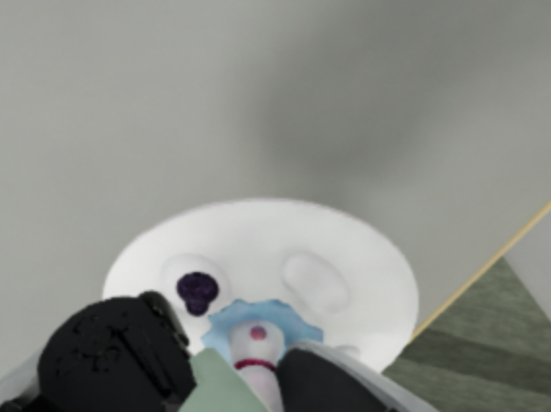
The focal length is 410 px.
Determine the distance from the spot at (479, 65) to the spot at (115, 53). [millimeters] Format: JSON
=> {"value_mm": 189}
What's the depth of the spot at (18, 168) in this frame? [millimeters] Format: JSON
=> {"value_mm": 237}
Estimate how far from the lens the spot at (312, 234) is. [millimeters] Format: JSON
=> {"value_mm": 120}
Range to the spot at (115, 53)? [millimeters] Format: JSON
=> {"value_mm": 200}
